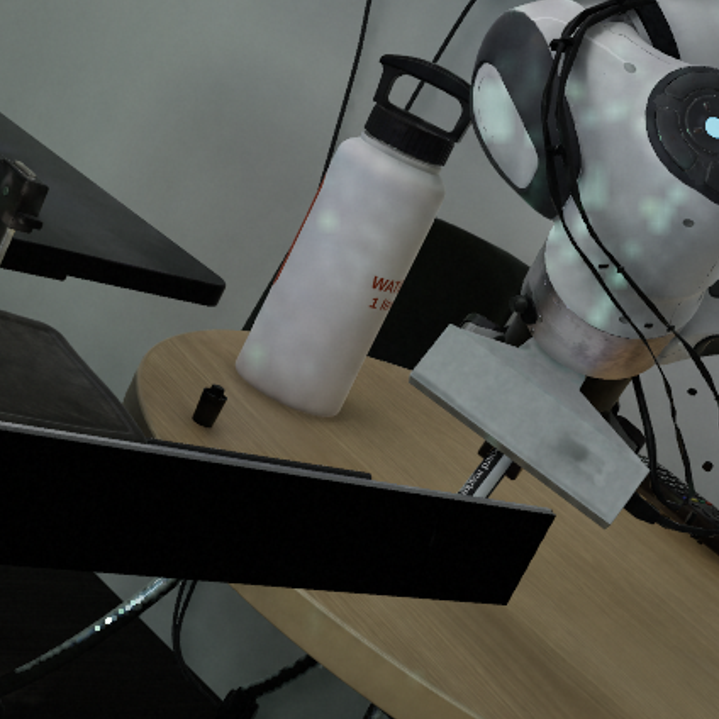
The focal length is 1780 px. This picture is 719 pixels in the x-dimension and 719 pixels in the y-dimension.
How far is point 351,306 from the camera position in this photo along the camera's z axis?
135.2cm

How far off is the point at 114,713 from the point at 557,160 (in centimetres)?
157.4

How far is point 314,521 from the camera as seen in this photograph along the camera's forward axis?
0.412 m

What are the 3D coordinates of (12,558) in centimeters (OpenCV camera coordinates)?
(-6.8, 3.9, 35.0)

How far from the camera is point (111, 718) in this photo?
229.4cm

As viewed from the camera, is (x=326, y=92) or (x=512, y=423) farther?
(x=326, y=92)

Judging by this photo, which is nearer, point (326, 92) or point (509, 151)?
point (509, 151)

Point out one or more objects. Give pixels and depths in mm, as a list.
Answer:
- white bottle (367, 226): 1335 mm

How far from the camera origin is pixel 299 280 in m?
1.357

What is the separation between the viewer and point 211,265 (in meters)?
2.602

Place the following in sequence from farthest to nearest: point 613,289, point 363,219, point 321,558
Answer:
point 363,219 > point 613,289 > point 321,558

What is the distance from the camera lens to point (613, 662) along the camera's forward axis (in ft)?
3.859

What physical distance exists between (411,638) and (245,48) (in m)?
1.691

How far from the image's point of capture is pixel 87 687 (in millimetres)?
2339

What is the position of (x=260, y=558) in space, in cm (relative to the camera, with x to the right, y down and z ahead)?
(-2.3, 4.5, 40.5)

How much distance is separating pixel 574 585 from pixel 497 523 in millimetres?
840

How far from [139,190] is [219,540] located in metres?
2.366

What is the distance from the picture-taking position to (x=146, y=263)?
3.505ft
